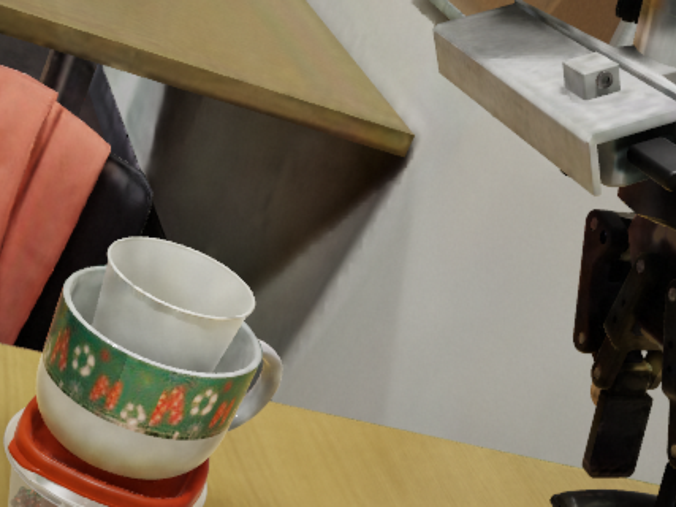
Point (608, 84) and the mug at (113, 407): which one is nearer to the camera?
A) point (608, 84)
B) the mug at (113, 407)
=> A
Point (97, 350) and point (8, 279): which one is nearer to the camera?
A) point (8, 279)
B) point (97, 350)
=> B
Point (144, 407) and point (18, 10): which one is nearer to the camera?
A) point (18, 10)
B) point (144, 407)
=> B
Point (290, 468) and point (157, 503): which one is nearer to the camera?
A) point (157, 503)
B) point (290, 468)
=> A
